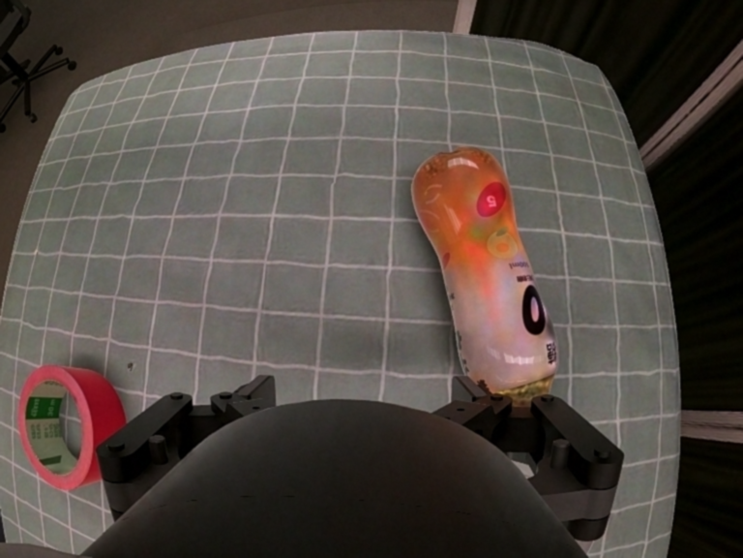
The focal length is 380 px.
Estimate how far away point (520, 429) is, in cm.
12.0
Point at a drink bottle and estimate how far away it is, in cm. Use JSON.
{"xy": [455, 184], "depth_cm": 22.6}
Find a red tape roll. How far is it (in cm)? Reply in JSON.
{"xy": [38, 406], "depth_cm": 22.5}
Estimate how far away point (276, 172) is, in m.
0.306
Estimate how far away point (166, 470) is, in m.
0.082
